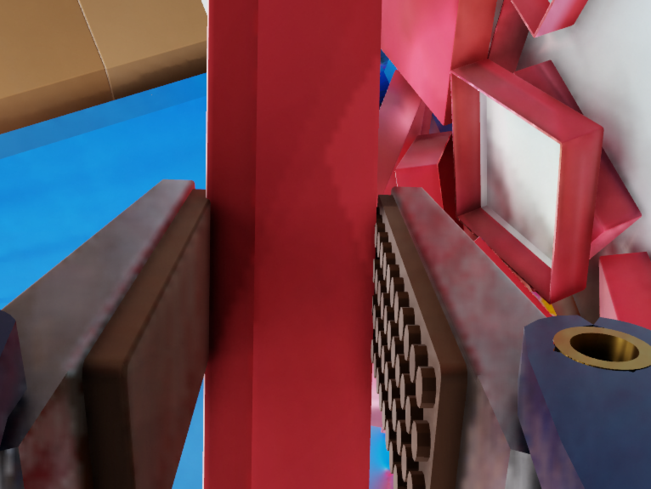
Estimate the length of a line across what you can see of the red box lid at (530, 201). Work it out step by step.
Actual size: about 10.1 cm
Edges: (526, 81), (534, 289)
Size in the image = sqrt((534 - 526)^2 + (289 - 81)^2) = 208 px
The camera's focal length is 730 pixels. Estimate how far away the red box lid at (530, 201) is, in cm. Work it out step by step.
Distance from the camera = focal length * actual size / size in the image = 730 * 10.1 / 208 = 35.4 cm
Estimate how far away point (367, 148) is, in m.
0.094
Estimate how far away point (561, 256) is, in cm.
33.8
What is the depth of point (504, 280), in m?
0.068
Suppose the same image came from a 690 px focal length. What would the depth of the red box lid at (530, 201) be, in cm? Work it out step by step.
Distance from the camera = focal length * actual size / size in the image = 690 * 10.1 / 208 = 33.5 cm
